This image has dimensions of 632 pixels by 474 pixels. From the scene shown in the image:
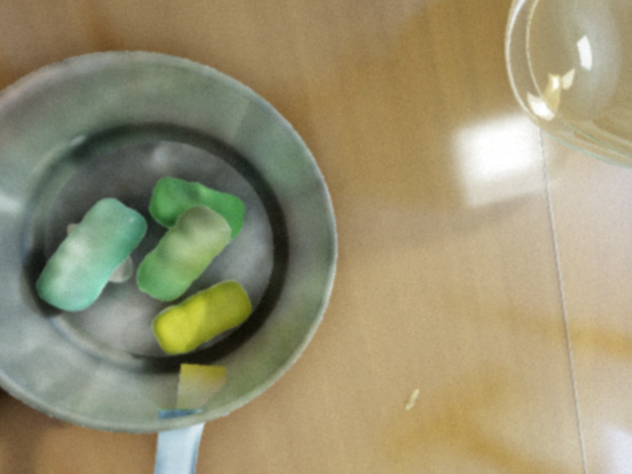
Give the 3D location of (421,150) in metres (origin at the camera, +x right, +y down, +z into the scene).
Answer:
(0.031, -0.025, 0.112)

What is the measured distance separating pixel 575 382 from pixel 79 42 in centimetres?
18.6

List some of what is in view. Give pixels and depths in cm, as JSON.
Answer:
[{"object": "green jelly sweet", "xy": [102, 244], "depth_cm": 7.0}, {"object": "yellow jelly sweet", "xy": [185, 328], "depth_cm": 7.6}]

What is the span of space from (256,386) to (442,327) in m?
0.07

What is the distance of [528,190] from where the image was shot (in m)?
0.13

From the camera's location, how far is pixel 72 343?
7.4cm

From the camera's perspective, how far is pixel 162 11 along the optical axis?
0.288ft

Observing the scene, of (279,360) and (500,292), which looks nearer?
(279,360)

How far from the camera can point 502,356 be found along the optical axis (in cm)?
12.3

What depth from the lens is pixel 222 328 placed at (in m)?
0.08

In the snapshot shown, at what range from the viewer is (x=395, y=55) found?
11.0 centimetres

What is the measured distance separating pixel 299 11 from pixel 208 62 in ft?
0.09

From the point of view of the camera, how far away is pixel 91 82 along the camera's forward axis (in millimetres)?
62

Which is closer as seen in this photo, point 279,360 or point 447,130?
point 279,360

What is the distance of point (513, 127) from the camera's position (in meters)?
0.12

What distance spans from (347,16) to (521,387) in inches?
5.15

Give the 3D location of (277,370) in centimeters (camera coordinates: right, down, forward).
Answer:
(-0.7, 2.5, 6.4)

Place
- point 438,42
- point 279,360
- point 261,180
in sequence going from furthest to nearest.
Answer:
point 438,42 → point 261,180 → point 279,360
